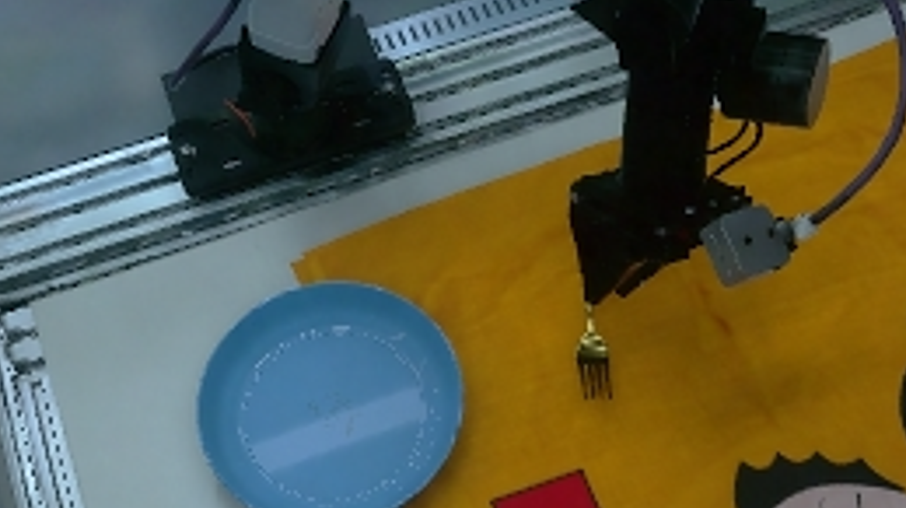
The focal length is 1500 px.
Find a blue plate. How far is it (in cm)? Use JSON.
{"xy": [379, 401], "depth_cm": 113.2}
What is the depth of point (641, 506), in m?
1.078
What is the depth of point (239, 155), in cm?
122.5
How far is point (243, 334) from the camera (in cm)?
115.4
